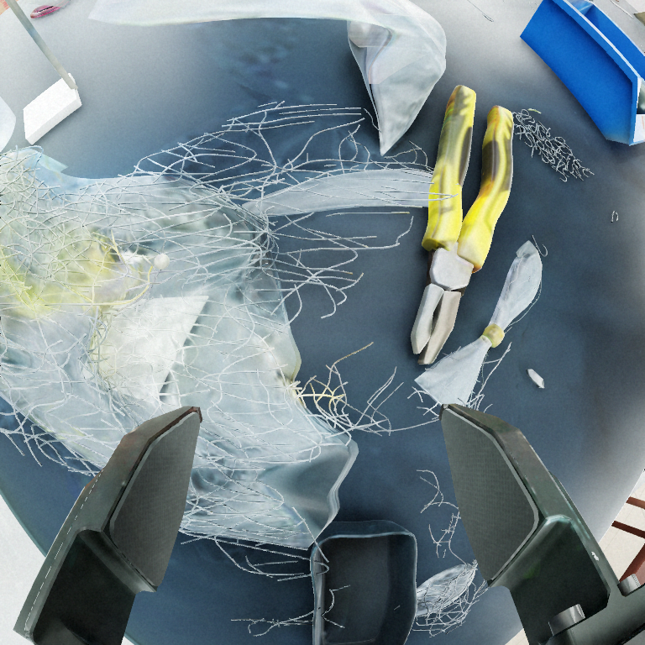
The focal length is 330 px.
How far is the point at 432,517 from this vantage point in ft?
0.52

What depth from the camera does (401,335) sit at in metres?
0.17

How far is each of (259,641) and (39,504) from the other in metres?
0.17

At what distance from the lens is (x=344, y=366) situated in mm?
169

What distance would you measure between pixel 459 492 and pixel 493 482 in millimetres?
19

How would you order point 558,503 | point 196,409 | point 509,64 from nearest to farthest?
point 558,503, point 196,409, point 509,64

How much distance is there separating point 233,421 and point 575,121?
0.38 meters

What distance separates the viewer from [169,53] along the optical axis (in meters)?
0.20

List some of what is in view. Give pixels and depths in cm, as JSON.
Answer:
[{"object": "white stand", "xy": [43, 111], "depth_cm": 17.1}, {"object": "blue bin", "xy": [610, 90], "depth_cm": 17.8}]

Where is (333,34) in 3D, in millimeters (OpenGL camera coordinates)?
(10, 241, -206)

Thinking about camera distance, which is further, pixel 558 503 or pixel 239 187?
pixel 239 187

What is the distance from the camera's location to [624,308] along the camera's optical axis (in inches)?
7.41

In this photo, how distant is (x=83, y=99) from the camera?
7.29 inches

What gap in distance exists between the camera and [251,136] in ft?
0.61

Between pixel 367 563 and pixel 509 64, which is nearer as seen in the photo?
pixel 367 563

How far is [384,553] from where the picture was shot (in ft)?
0.50

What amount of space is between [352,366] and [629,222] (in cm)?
29.0

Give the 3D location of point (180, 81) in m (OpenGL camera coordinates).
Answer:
(-0.108, 0.184, -0.190)
